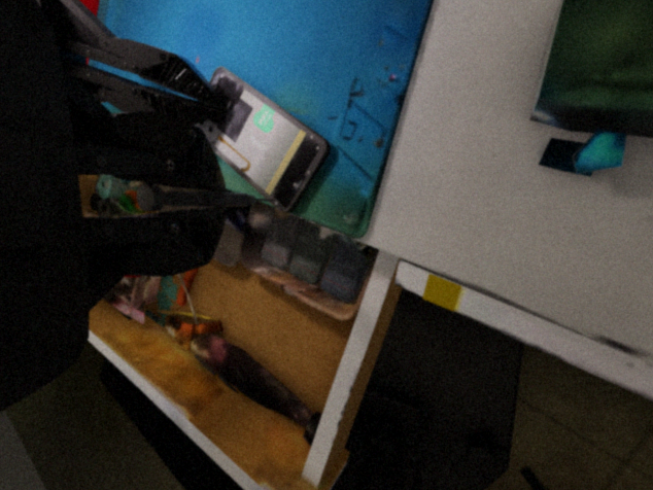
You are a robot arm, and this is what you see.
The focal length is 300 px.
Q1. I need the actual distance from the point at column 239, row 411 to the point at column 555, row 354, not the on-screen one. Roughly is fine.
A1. 13 inches

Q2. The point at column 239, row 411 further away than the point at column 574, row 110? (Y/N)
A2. Y

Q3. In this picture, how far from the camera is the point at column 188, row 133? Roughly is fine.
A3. 5 inches

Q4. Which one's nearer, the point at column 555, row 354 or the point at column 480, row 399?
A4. the point at column 555, row 354

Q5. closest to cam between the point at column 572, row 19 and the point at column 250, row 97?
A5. the point at column 572, row 19

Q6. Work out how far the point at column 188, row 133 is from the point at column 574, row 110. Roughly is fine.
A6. 8 inches

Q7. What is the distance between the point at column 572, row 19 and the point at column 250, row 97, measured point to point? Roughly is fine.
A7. 9 inches

